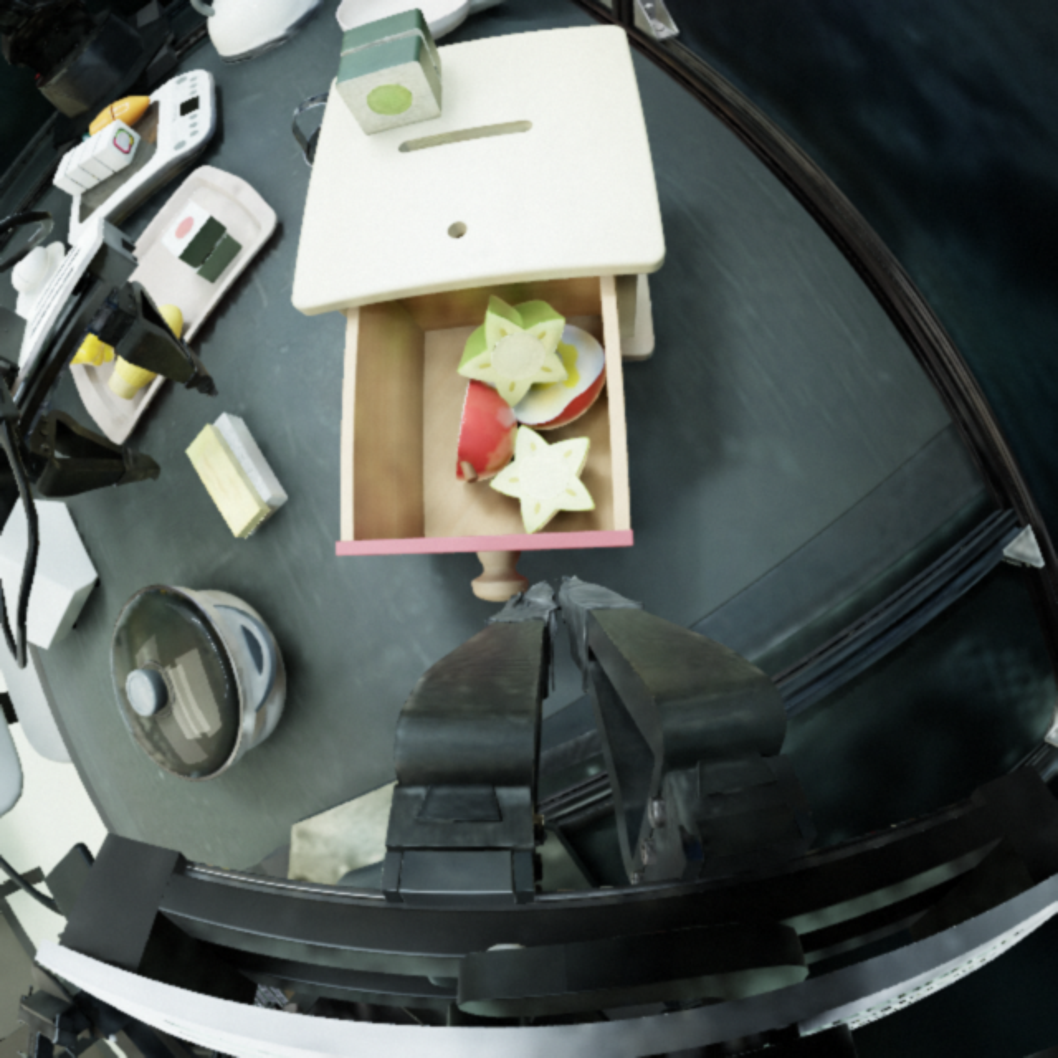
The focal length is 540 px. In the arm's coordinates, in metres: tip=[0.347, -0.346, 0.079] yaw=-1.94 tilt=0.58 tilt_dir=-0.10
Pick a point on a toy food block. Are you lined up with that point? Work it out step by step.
Toy food block: at (386, 96)
Where the gripper would land: (582, 569)
Offset right in the image ~ -0.059 m
Offset up in the image ~ 0.200 m
Image right, in the arm's axes = (cos(yaw), sin(yaw)) = (cos(-1.94), sin(-1.94)) = (-0.361, -0.933)
Image up, in the arm's axes = (-sin(yaw), cos(yaw)) = (0.933, -0.361)
Move = offset right * image right + offset up * image up = -0.059 * (-0.361, -0.933) + 0.200 * (0.933, -0.361) = (0.208, -0.017) m
New position = tip + move = (0.347, -0.346) + (0.208, -0.017) = (0.555, -0.363) m
Length of the move = sqrt(0.208**2 + (-0.017)**2) = 0.209 m
Lined up (within 0.02 m)? 0.209 >= 0.02, so no
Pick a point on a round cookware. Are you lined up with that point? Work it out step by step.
Round cookware: at (185, 728)
Where the gripper would land: (582, 569)
Offset right in the image ~ -0.215 m
Offset up in the image ~ -0.082 m
Image right, in the arm's axes = (cos(yaw), sin(yaw)) = (cos(-1.94), sin(-1.94)) = (-0.361, -0.933)
Image up, in the arm's axes = (-sin(yaw), cos(yaw)) = (0.933, -0.361)
Move = offset right * image right + offset up * image up = -0.215 * (-0.361, -0.933) + (-0.082) * (0.933, -0.361) = (0.001, 0.230) m
New position = tip + move = (0.347, -0.346) + (0.001, 0.230) = (0.348, -0.116) m
Length of the move = sqrt(0.001**2 + 0.230**2) = 0.230 m
Lined up (within 0.02 m)? 0.230 >= 0.02, so no
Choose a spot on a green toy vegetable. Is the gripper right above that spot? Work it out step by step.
Green toy vegetable: at (521, 336)
Where the gripper would land: (582, 569)
Offset right in the image ~ -0.016 m
Offset up in the image ~ 0.100 m
Image right, in the arm's axes = (cos(yaw), sin(yaw)) = (cos(-1.94), sin(-1.94)) = (-0.361, -0.933)
Image up, in the arm's axes = (-sin(yaw), cos(yaw)) = (0.933, -0.361)
Move = offset right * image right + offset up * image up = -0.016 * (-0.361, -0.933) + 0.100 * (0.933, -0.361) = (0.099, -0.021) m
New position = tip + move = (0.347, -0.346) + (0.099, -0.021) = (0.446, -0.367) m
Length of the move = sqrt(0.099**2 + (-0.021)**2) = 0.101 m
Lined up (within 0.02 m)? 0.101 >= 0.02, so no
